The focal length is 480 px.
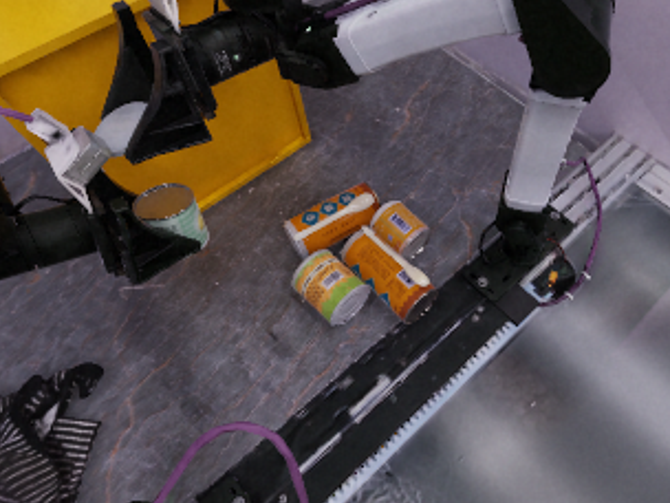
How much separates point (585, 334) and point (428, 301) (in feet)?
0.774

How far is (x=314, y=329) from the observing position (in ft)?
2.372

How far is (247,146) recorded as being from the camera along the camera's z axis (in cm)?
83.2

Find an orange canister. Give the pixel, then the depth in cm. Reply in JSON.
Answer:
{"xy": [413, 298], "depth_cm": 65.1}

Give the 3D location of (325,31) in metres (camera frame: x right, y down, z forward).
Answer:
(-0.006, -0.213, 0.473)

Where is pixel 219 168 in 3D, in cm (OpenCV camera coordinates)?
(-18.3, -13.6, 82.6)

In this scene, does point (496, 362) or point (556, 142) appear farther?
point (496, 362)

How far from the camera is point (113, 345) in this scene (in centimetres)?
75.4

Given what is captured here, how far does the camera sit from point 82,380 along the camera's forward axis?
72.0cm

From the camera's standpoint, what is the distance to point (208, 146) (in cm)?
78.1

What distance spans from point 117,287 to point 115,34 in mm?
380

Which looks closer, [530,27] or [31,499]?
[530,27]

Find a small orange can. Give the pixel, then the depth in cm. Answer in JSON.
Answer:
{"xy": [413, 239], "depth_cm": 71.1}

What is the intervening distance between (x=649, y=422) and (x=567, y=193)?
0.385m

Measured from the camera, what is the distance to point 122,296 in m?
0.792

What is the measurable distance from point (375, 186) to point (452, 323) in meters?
0.284

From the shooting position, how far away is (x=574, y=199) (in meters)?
0.771

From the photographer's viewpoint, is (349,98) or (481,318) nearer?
(481,318)

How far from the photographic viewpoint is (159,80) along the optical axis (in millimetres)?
461
